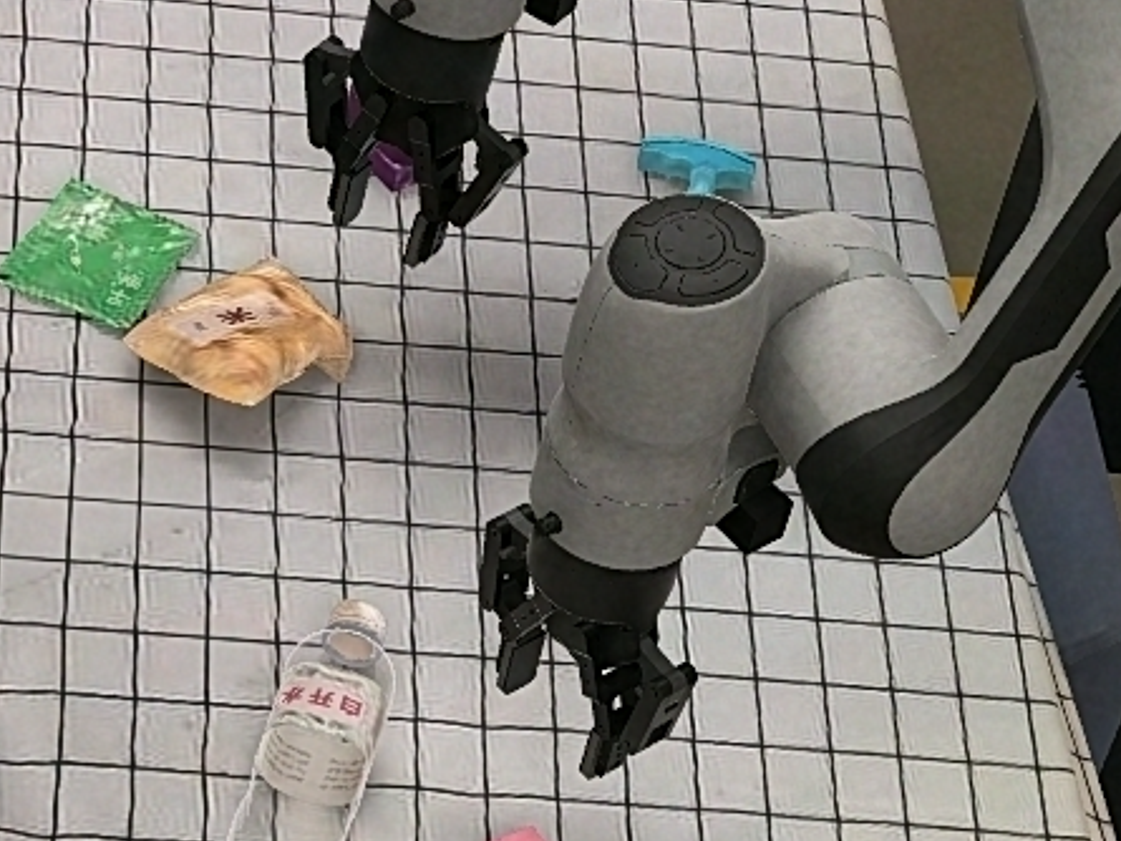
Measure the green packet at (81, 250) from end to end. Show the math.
Real span ~ 8.8 cm
Edge pixels: (31, 229), (163, 284)
Apparent span = sqrt((163 - 31)**2 + (284 - 229)**2) = 143 px
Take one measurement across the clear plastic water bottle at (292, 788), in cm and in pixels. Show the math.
Real span ~ 5.7 cm
Edge pixels: (252, 776), (357, 810)
Apparent span = sqrt((357 - 252)**2 + (810 - 776)**2) = 110 px
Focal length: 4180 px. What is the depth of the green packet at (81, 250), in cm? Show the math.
Distance = focal length * real span / apparent span = 4180 * 8.8 / 143 = 257.2 cm
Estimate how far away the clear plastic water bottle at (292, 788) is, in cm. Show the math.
Distance = focal length * real span / apparent span = 4180 * 5.7 / 110 = 216.6 cm
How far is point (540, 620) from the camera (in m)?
2.10
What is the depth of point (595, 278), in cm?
191.1
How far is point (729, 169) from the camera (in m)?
2.53
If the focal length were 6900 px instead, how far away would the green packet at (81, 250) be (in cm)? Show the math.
Distance = focal length * real span / apparent span = 6900 * 8.8 / 143 = 424.6 cm
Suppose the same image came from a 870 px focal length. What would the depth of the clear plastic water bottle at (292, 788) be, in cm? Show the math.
Distance = focal length * real span / apparent span = 870 * 5.7 / 110 = 45.1 cm
